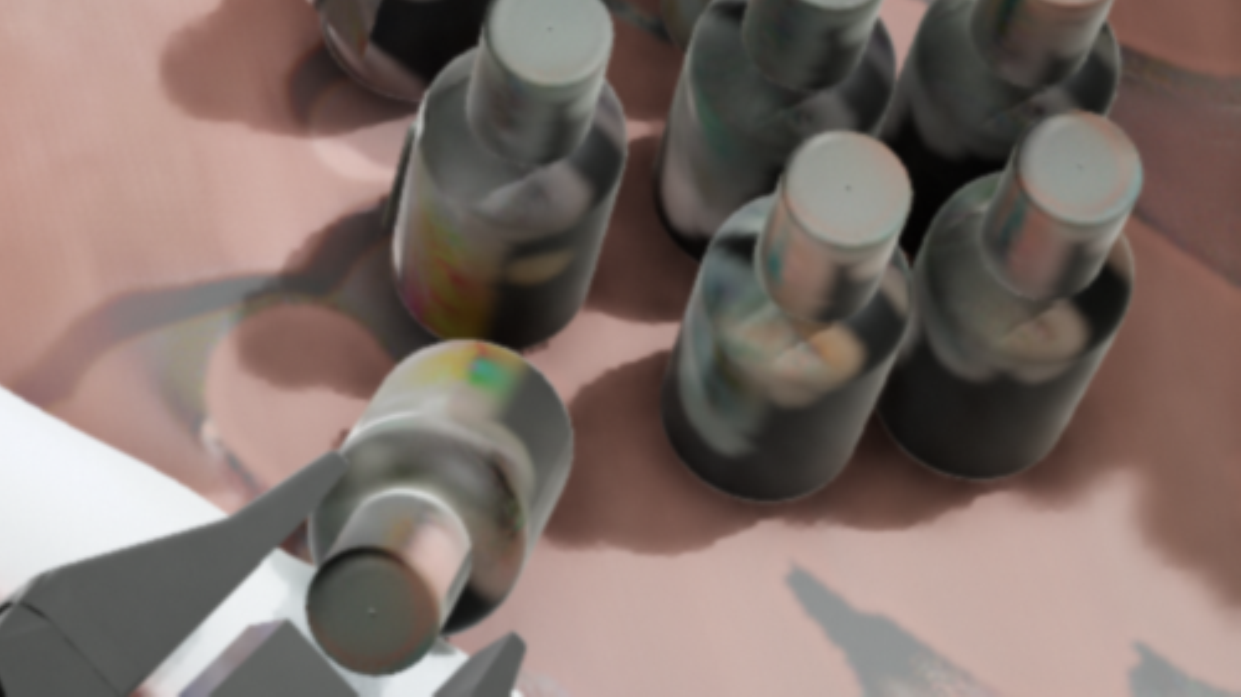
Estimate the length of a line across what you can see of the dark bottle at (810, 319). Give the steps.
Actual span ≈ 3.5 cm
Endpoints: (696, 280), (898, 350)
Span in the image = √((898 - 696)² + (350 - 280)²) = 214 px
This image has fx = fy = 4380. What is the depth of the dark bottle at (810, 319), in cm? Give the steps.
Depth = focal length · actual span / span in the image = 4380 · 3.5 / 214 = 71.6 cm
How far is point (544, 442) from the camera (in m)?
0.716
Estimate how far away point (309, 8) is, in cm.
79.3
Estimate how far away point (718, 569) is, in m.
0.749
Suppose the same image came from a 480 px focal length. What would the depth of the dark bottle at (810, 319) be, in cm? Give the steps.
Depth = focal length · actual span / span in the image = 480 · 3.5 / 214 = 7.9 cm
